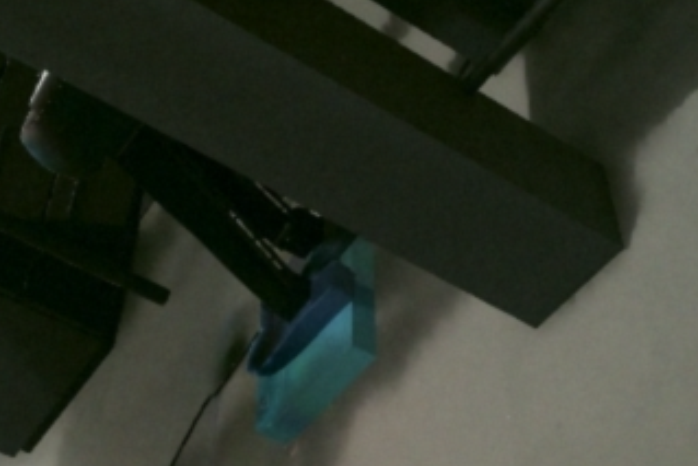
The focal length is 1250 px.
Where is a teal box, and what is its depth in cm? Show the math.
Location: (276, 394)
Edge pixels: (269, 438), (374, 283)
Size in the image = √((374 - 269)² + (438 - 283)²) = 187 px
Real size ≈ 26.6 cm
Distance from the camera = focal length × real size / size in the image = 1250 × 26.6 / 187 = 177.8 cm
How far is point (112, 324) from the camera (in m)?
2.93
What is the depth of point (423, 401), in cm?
149.9
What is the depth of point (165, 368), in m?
2.46
